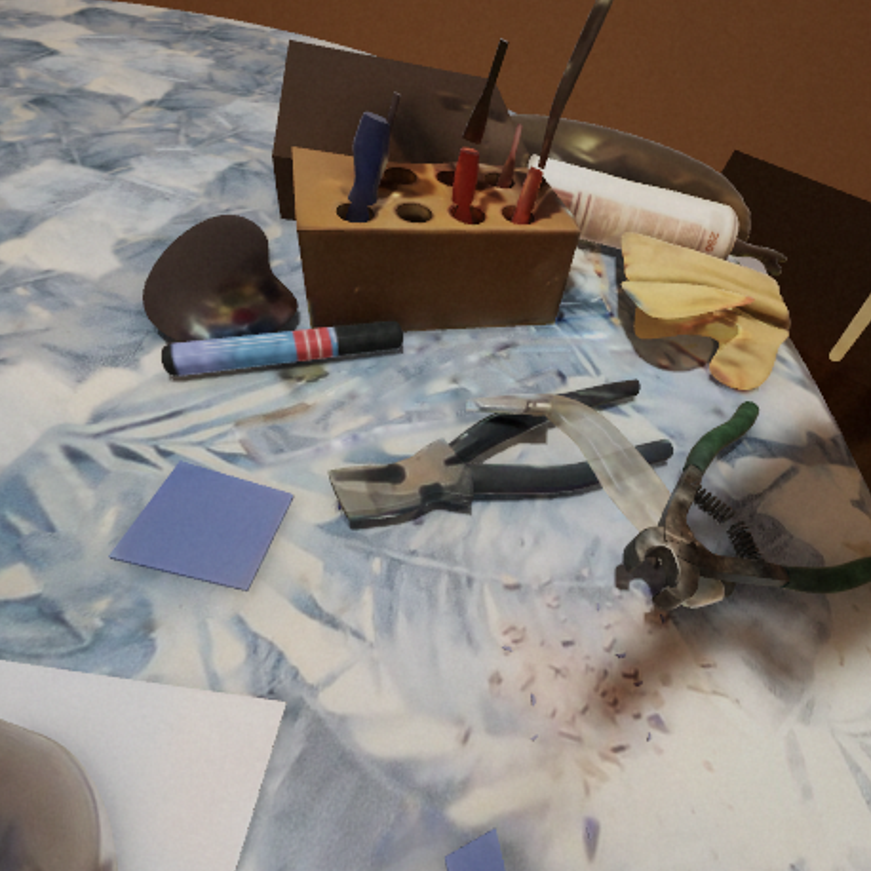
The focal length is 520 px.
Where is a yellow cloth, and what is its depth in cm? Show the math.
Location: (668, 278)
Edges: (624, 290), (783, 341)
Span in the image = sqrt((783 - 624)^2 + (341 - 290)^2) = 167 px
True span ≈ 13.3 cm
Distance from the camera = focal length * true span / span in the image = 520 * 13.3 / 167 = 41.4 cm
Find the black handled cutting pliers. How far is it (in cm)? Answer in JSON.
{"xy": [390, 489], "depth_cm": 25.9}
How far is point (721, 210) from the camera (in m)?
0.438
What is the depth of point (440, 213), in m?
0.320
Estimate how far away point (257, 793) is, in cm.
18.9
